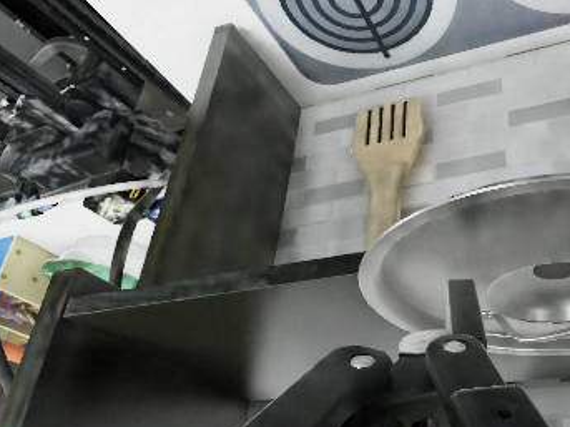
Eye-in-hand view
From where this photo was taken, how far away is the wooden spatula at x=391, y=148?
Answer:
369 millimeters
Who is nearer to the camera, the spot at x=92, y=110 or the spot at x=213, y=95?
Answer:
the spot at x=213, y=95
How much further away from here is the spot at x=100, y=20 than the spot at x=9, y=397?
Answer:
220 millimeters
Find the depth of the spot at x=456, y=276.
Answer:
174 millimeters
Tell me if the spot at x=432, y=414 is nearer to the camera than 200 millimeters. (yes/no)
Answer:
yes
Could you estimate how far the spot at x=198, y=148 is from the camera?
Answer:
348 millimeters
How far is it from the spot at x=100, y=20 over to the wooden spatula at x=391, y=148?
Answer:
237 millimeters
